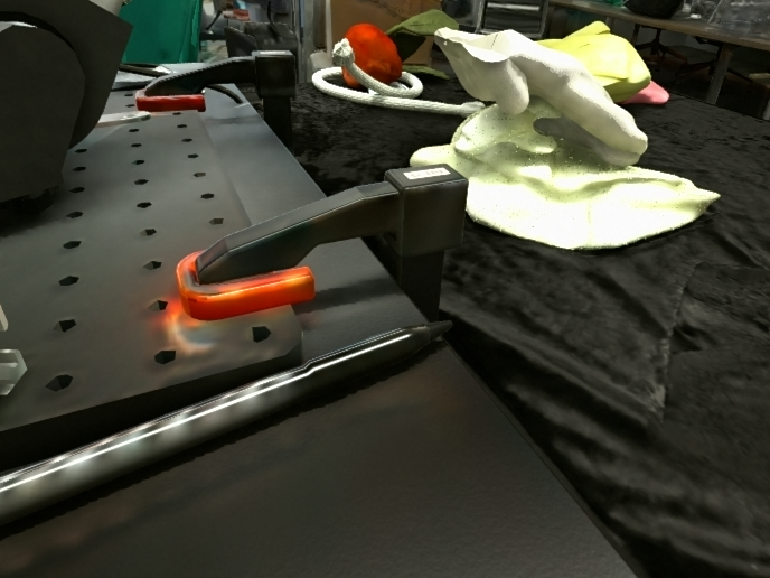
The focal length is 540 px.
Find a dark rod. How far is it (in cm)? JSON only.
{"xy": [47, 488], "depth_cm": 11.8}
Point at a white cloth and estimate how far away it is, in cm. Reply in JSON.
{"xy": [593, 111], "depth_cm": 38.3}
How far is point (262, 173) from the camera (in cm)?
29.4
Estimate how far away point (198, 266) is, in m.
0.17
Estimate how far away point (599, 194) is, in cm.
40.7
